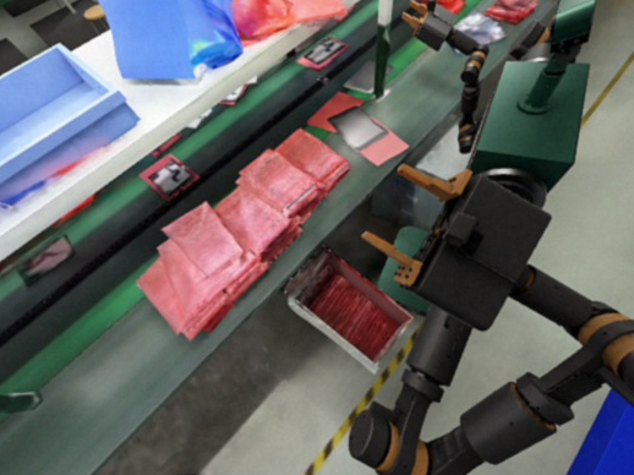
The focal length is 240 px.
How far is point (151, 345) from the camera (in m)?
0.92
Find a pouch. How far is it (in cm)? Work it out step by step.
Position in the image: (244, 222)
Edges: (234, 234), (264, 202)
Apparent size = sqrt((264 - 234)^2 + (234 - 202)^2) = 44 px
True size: about 17.6 cm
Depth = focal length * true size / apparent size = 240 * 17.6 / 44 = 96.0 cm
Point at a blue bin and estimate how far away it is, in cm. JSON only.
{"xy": [25, 104], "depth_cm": 74.1}
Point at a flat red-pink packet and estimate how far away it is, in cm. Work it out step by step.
Position in the image: (143, 174)
Edges: (156, 190), (181, 162)
Apparent size = sqrt((181 - 156)^2 + (190 - 162)^2) = 38 px
True size: about 19.5 cm
Depth = focal length * true size / apparent size = 240 * 19.5 / 38 = 123.2 cm
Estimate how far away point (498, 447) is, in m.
0.29
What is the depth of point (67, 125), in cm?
57.6
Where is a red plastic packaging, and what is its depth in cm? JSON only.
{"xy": [280, 14], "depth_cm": 76.5}
